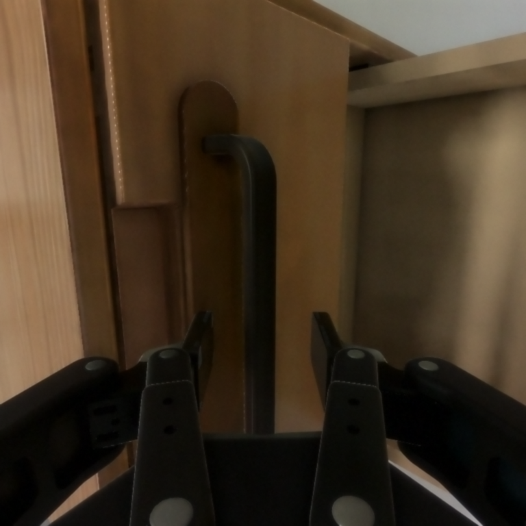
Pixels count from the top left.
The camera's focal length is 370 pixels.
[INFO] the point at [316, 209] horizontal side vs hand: right
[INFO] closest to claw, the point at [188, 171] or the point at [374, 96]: the point at [188, 171]
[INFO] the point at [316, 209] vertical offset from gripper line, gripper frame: 44 mm up
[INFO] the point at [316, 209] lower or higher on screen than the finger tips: higher
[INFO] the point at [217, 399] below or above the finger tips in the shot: below
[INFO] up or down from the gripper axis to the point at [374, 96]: up
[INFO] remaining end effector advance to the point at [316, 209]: 81 mm
